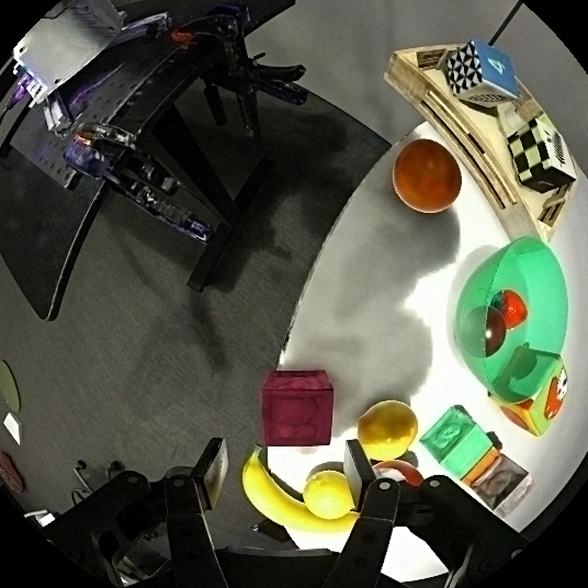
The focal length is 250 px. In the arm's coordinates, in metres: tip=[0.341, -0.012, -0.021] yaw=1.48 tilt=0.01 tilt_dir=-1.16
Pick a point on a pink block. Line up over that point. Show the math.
Pink block: at (300, 416)
Spot straight below the gripper: (286, 407)
Gap right in the picture ≈ 0.010 m
Gap up in the picture ≈ -0.008 m
Picture right, in the arm's axes = (cos(yaw), sin(yaw)) = (cos(1.48), sin(1.48)) = (0.091, 0.996)
Picture up, in the arm's axes = (-sin(yaw), cos(yaw)) = (-0.996, 0.091)
Move = gap right · picture right + gap up · picture up = 0.010 · (0.091, 0.996) + (-0.008) · (-0.996, 0.091) = (0.009, 0.009) m
New position = tip + move = (0.341, -0.012) + (0.009, 0.009) = (0.350, -0.003) m
Length of the move = √(0.009² + 0.009²) = 0.013 m
Already lined up (within 0.02 m)? 0.013 < 0.02, so yes
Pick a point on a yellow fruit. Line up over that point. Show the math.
Yellow fruit: at (395, 430)
Spot straight below the gripper: (286, 407)
Gap right in the picture ≈ 0.091 m
Gap up in the picture ≈ -0.030 m
Picture right, in the arm's axes = (cos(yaw), sin(yaw)) = (cos(1.48), sin(1.48)) = (0.091, 0.996)
Picture up, in the arm's axes = (-sin(yaw), cos(yaw)) = (-0.996, 0.091)
Move = gap right · picture right + gap up · picture up = 0.091 · (0.091, 0.996) + (-0.030) · (-0.996, 0.091) = (0.038, 0.088) m
New position = tip + move = (0.341, -0.012) + (0.038, 0.088) = (0.379, 0.076) m
Length of the move = √(0.038² + 0.088²) = 0.096 m
Already lined up (within 0.02 m)? 0.096 ≥ 0.02, so no
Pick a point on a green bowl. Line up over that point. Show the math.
Green bowl: at (529, 260)
Spot straight below the gripper: (286, 407)
Gap right in the picture ≈ 0.253 m
Gap up in the picture ≈ 0.116 m
Picture right, in the arm's axes = (cos(yaw), sin(yaw)) = (cos(1.48), sin(1.48)) = (0.091, 0.996)
Picture up, in the arm's axes = (-sin(yaw), cos(yaw)) = (-0.996, 0.091)
Move = gap right · picture right + gap up · picture up = 0.253 · (0.091, 0.996) + 0.116 · (-0.996, 0.091) = (-0.093, 0.263) m
New position = tip + move = (0.341, -0.012) + (-0.093, 0.263) = (0.248, 0.251) m
Length of the move = √((-0.093)² + 0.263²) = 0.279 m
Already lined up (within 0.02 m)? 0.279 ≥ 0.02, so no
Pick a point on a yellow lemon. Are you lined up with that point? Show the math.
Yellow lemon: at (331, 486)
Spot straight below the gripper: (286, 407)
Gap right in the picture ≈ 0.042 m
Gap up in the picture ≈ -0.098 m
Picture right, in the arm's axes = (cos(yaw), sin(yaw)) = (cos(1.48), sin(1.48)) = (0.091, 0.996)
Picture up, in the arm's axes = (-sin(yaw), cos(yaw)) = (-0.996, 0.091)
Move = gap right · picture right + gap up · picture up = 0.042 · (0.091, 0.996) + (-0.098) · (-0.996, 0.091) = (0.101, 0.033) m
New position = tip + move = (0.341, -0.012) + (0.101, 0.033) = (0.442, 0.021) m
Length of the move = √(0.101² + 0.033²) = 0.106 m
Lined up (within 0.02 m)? 0.106 ≥ 0.02, so no
